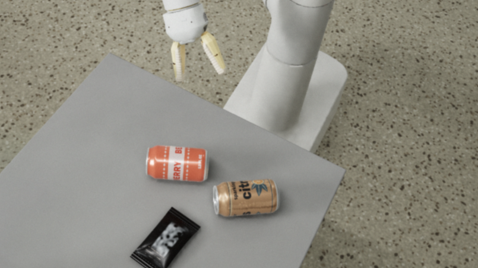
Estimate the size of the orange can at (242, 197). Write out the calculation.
True span: about 12.8 cm
Opposite edges: (213, 200), (279, 195)
Apparent span = sqrt((279 - 213)^2 + (200 - 195)^2) = 66 px
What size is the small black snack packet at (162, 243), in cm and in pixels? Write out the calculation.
True span: about 12.4 cm
Opposite edges: (144, 267), (185, 215)
Apparent span = sqrt((185 - 144)^2 + (267 - 215)^2) = 66 px
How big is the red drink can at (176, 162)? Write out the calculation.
True span: about 11.7 cm
Opposite edges: (146, 161), (208, 165)
Apparent span = sqrt((208 - 146)^2 + (165 - 161)^2) = 62 px
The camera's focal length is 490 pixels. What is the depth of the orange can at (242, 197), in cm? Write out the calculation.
Depth = focal length * true span / apparent span = 490 * 12.8 / 66 = 95.0 cm
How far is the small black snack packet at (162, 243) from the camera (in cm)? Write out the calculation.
Depth = focal length * true span / apparent span = 490 * 12.4 / 66 = 92.1 cm
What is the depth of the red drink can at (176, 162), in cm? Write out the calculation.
Depth = focal length * true span / apparent span = 490 * 11.7 / 62 = 92.5 cm
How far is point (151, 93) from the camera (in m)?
1.072
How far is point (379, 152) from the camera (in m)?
2.085
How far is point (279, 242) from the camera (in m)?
0.925
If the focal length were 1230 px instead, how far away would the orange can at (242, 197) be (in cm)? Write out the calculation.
Depth = focal length * true span / apparent span = 1230 * 12.8 / 66 = 238.5 cm
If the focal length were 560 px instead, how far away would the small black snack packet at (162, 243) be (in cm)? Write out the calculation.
Depth = focal length * true span / apparent span = 560 * 12.4 / 66 = 105.2 cm
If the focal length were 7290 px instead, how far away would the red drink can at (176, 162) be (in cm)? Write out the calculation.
Depth = focal length * true span / apparent span = 7290 * 11.7 / 62 = 1375.7 cm
